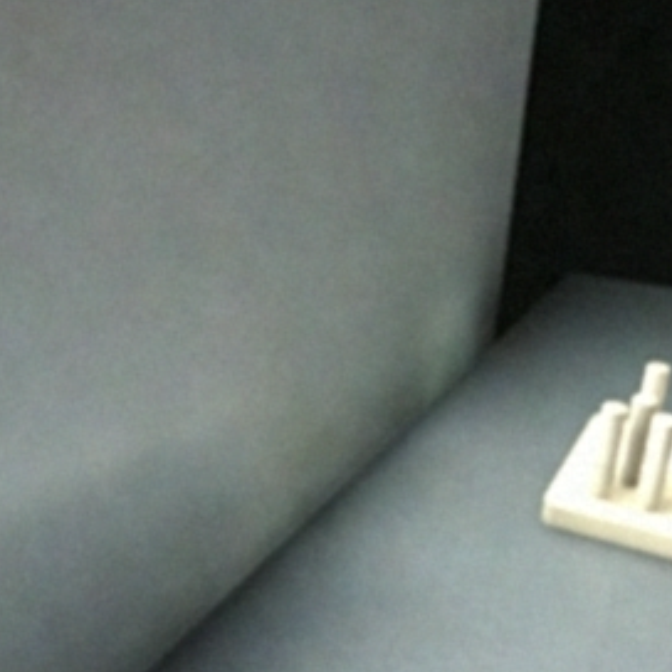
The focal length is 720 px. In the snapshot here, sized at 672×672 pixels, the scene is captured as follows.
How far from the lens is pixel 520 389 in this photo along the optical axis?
42.0cm

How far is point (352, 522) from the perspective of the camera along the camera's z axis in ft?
0.899

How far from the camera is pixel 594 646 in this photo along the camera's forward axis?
201 millimetres

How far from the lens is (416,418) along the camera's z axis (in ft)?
1.226

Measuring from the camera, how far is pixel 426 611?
0.220 meters

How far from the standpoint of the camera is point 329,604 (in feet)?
0.738

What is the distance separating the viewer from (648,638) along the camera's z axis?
0.203 metres

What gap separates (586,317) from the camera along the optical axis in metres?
0.585
